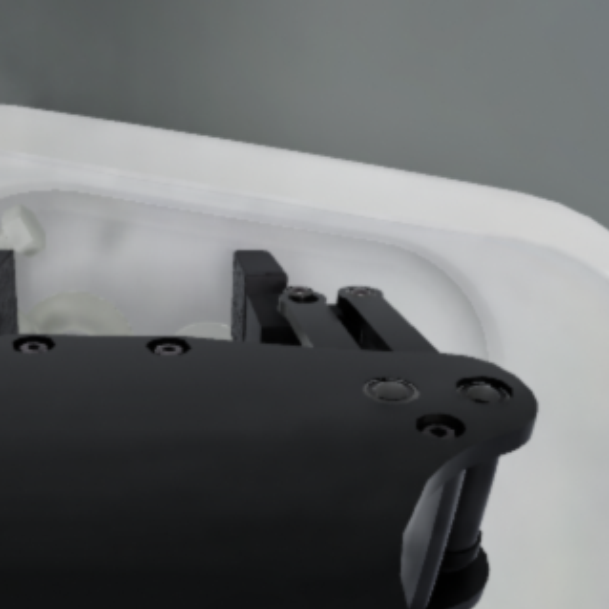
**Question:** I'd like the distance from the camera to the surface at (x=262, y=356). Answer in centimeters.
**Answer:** approx. 7.3cm

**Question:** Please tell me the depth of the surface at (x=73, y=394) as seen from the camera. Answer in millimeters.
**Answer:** approx. 60mm

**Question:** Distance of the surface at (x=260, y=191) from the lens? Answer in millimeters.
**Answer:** approx. 73mm

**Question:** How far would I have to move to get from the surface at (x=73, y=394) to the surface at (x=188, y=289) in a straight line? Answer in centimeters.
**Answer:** approx. 7.8cm

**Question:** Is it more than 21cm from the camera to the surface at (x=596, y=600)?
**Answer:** no

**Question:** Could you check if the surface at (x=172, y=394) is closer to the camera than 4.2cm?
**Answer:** no

